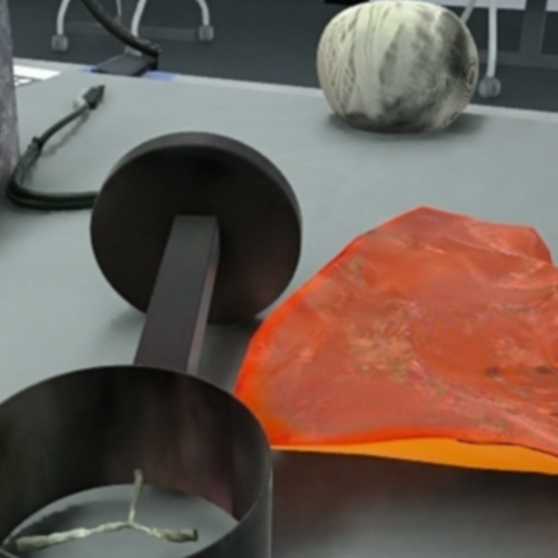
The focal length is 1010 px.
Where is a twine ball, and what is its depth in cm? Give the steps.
Position in the image: (417, 83)
Opposite edges: (317, 67), (477, 67)
Size in the image = 477 − 317 = 160 px
Real size ≈ 8.6 cm
Distance = focal length × real size ÷ size in the image = 1010 × 8.6 ÷ 160 = 54.3 cm
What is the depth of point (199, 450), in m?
0.259
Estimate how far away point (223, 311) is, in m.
0.360
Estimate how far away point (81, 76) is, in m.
0.693
